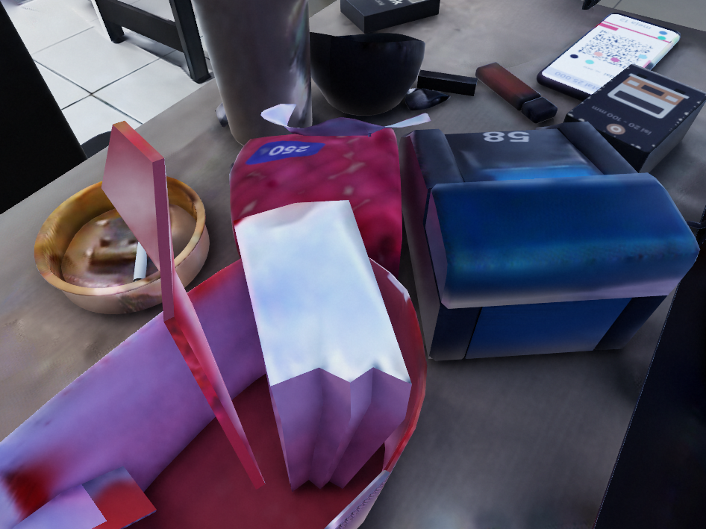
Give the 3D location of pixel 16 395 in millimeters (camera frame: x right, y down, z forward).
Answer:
(-174, 68, 255)

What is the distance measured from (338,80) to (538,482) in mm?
295

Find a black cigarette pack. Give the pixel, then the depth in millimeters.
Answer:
(370, 4), 489 millimeters

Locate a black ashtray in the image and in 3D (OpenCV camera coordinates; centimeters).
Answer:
[353, 72], at (0.0, -13.9, 35.8)

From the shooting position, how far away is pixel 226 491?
8.67 inches

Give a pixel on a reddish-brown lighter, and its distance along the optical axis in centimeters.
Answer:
[533, 102], 39.4 centimeters

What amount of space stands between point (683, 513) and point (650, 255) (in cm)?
38.7

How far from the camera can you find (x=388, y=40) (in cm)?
42.0

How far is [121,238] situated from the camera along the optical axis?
1.025 feet

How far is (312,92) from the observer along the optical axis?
426 millimetres

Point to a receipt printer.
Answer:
(566, 239)

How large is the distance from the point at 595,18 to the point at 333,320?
51.2 centimetres

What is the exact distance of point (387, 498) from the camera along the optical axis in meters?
0.221

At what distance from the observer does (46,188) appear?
0.354 metres

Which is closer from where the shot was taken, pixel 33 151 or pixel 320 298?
pixel 320 298

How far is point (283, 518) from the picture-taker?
0.213m

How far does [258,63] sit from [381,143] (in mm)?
100

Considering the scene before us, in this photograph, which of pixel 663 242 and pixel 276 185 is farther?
pixel 276 185

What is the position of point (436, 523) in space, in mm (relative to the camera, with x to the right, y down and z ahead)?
(36, 113, 214)

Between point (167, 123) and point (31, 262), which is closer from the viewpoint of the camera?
point (31, 262)

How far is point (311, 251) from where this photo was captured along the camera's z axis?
0.171 meters
